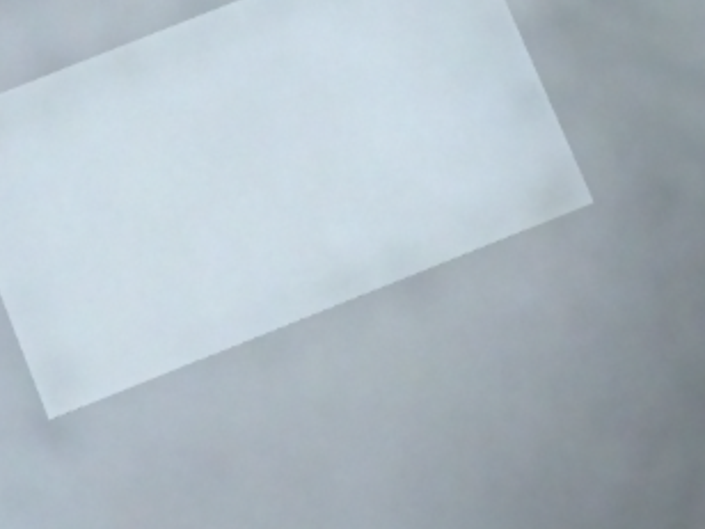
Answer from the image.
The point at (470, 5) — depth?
Close to 282 millimeters.
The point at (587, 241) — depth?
Close to 276 millimeters.
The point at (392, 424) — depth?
Close to 268 millimeters.
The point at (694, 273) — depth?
Close to 276 millimeters.
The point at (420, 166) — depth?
Close to 276 millimeters.
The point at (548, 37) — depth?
Close to 282 millimeters.
